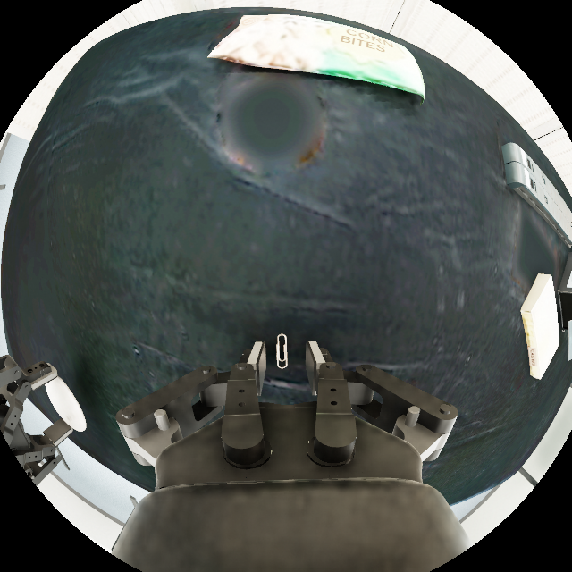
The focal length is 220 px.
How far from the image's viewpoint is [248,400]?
0.07m

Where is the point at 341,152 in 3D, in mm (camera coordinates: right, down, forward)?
(43, -104, 146)

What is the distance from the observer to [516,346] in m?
0.17

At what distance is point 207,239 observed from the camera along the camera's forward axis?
15.2 cm

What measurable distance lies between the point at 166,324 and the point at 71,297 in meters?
0.13

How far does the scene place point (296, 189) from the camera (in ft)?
0.49

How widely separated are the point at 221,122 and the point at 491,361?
1.201 feet

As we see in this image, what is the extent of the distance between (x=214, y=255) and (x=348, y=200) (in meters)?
0.11

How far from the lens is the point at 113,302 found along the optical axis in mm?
157

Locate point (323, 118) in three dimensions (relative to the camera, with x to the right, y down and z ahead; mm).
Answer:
(31, -137, 142)

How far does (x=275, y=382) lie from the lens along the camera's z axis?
0.16 meters

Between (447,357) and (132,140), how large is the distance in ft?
1.19

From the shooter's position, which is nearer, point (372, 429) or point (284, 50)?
point (372, 429)

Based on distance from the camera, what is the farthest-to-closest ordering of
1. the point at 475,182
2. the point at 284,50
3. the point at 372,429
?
the point at 475,182
the point at 284,50
the point at 372,429

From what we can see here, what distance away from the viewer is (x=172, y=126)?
0.14 meters

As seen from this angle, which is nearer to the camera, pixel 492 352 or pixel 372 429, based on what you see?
pixel 372 429

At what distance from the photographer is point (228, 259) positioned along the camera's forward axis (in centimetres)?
15.4
